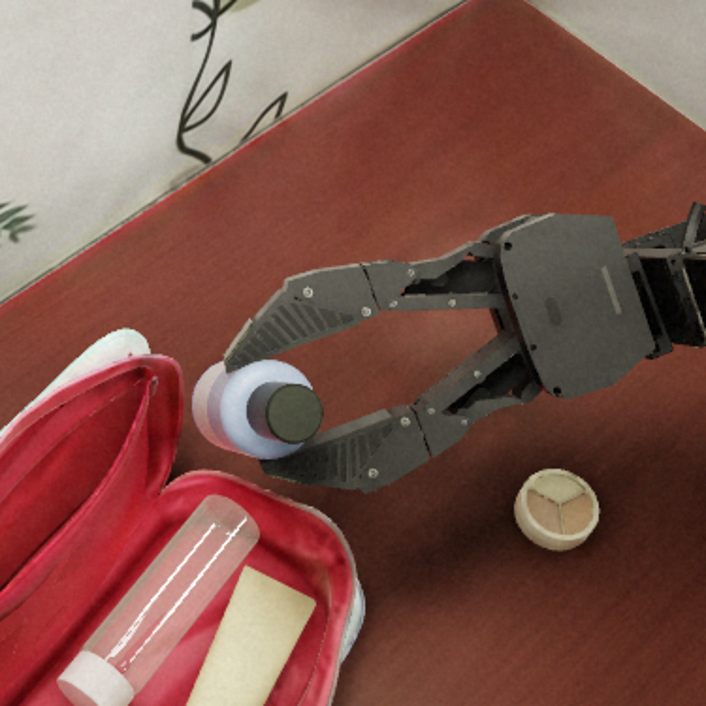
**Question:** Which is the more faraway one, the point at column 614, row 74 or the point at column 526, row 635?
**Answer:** point at column 614, row 74

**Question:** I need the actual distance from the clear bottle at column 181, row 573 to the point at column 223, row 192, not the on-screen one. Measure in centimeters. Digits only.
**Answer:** 29.2

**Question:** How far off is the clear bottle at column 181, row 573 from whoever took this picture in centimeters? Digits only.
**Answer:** 65.8

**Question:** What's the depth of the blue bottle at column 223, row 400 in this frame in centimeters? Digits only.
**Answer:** 57.9

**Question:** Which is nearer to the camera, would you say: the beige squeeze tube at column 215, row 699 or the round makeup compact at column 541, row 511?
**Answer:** beige squeeze tube

